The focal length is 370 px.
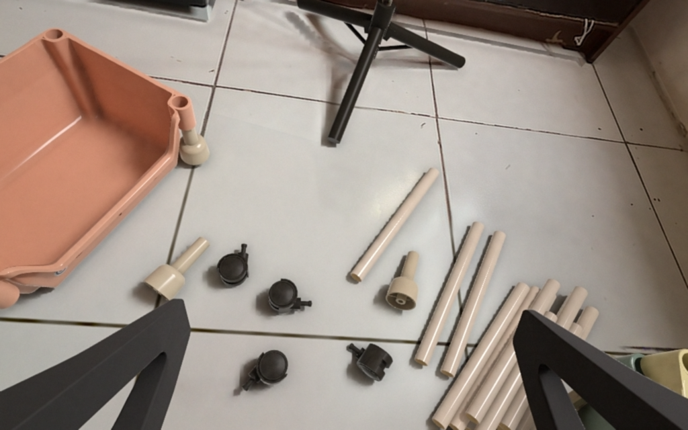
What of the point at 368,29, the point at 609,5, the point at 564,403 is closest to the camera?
the point at 564,403

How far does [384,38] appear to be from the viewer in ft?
2.153

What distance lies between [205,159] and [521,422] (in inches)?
21.65

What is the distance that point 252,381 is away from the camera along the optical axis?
0.427 metres

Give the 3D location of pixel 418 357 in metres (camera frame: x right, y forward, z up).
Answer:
(0.096, 0.475, -0.183)

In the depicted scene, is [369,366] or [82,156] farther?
[82,156]

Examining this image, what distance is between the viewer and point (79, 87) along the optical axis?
0.535 m

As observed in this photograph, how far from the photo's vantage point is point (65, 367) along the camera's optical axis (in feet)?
0.232

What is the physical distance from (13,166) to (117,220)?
177 millimetres

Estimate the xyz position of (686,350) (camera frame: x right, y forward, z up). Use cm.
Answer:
(31.2, 33.8, -12.3)

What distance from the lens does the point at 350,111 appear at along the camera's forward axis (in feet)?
2.026

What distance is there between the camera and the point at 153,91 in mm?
489

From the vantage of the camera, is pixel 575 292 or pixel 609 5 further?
pixel 609 5

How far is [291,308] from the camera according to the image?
473 millimetres

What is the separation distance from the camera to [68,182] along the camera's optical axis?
1.702ft

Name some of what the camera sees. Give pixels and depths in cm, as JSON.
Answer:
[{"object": "cream leg", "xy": [163, 281], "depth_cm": 44.3}, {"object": "black caster", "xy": [267, 370], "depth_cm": 42.3}, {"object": "black tripod stand", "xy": [377, 26], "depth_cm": 62.9}, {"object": "beige tube", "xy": [479, 289], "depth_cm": 53.2}]

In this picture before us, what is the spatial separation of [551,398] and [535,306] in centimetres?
48.3

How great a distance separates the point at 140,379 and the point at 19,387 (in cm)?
3.4
